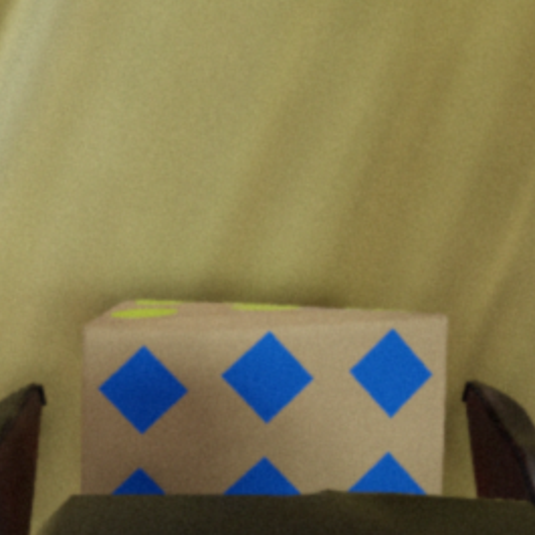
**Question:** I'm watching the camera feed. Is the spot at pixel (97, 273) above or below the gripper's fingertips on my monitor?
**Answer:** Above

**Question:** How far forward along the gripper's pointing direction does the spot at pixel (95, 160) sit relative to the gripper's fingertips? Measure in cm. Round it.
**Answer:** 5 centimetres

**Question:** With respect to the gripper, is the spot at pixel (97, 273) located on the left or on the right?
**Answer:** Left

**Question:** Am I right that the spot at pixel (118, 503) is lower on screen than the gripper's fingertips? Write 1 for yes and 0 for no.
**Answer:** 1

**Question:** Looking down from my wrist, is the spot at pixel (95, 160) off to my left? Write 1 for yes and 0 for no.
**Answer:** 1

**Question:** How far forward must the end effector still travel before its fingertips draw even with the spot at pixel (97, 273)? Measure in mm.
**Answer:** 32 millimetres

